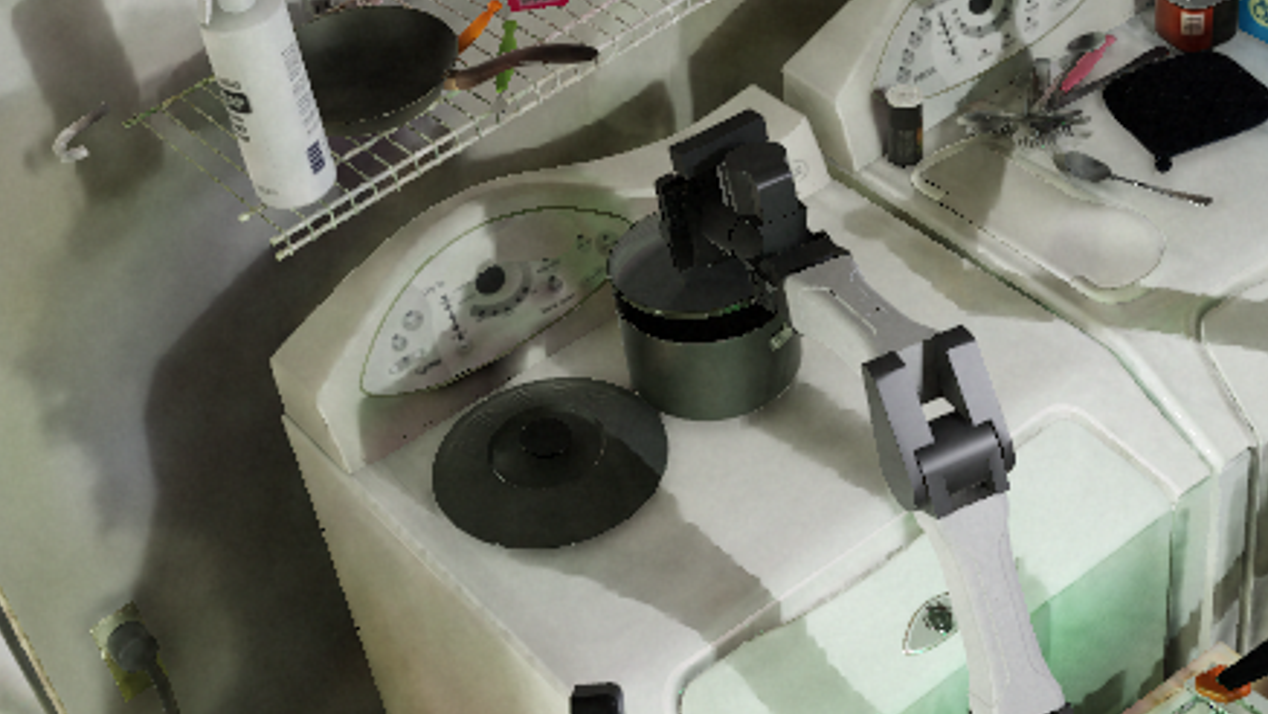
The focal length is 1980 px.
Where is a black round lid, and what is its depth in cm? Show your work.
Pixel: (509, 474)
Edges: (433, 462), (666, 462)
Span in the image = 666 - 433 = 233 px
Actual span: about 24.4 cm
Depth = focal length * actual span / span in the image = 1980 * 24.4 / 233 = 207.3 cm
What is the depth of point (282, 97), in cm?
180.8
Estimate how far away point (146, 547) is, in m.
2.373
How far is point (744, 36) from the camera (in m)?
2.639
